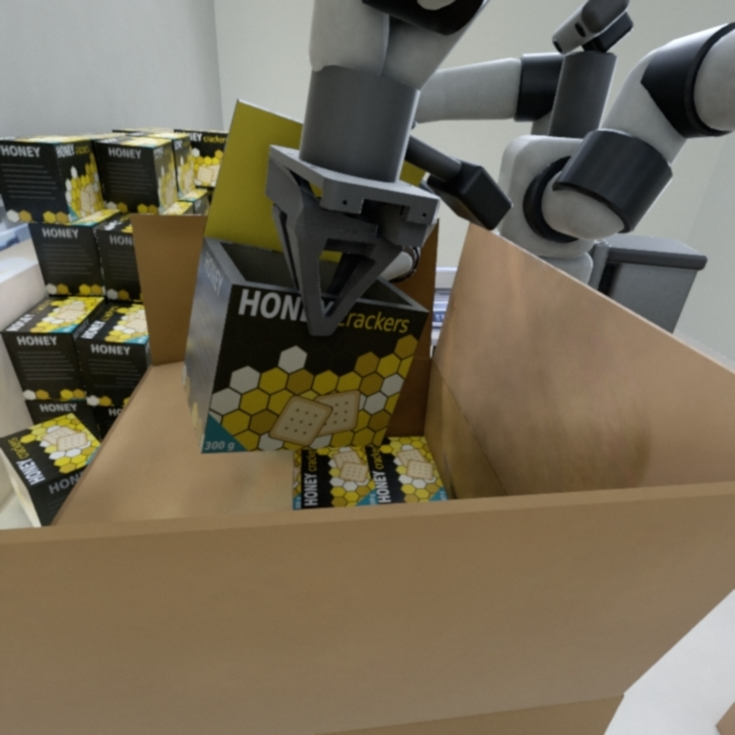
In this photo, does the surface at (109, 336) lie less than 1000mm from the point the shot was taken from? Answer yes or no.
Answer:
Yes
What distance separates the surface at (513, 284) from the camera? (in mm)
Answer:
Roughly 447mm
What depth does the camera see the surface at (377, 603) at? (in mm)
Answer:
Roughly 167mm
